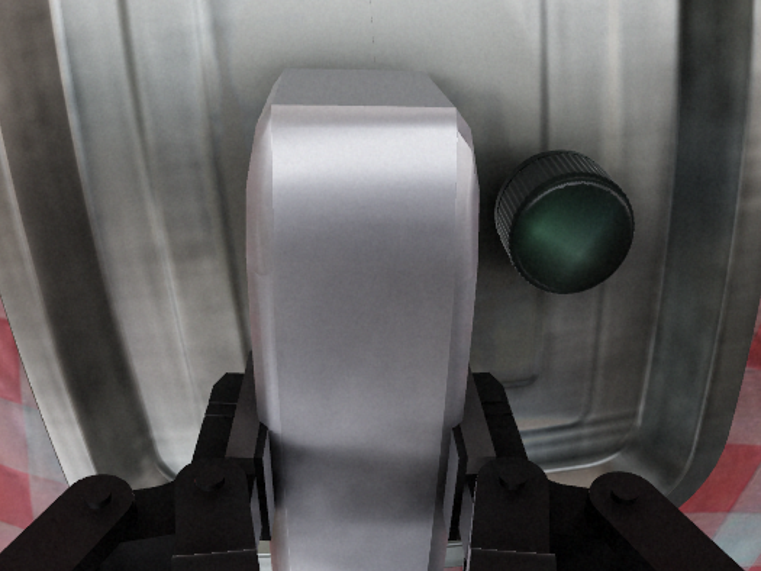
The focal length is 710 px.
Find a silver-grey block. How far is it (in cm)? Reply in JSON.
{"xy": [355, 180], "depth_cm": 10.7}
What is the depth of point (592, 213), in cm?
14.7
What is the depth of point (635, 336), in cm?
17.8
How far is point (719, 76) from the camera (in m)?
0.144
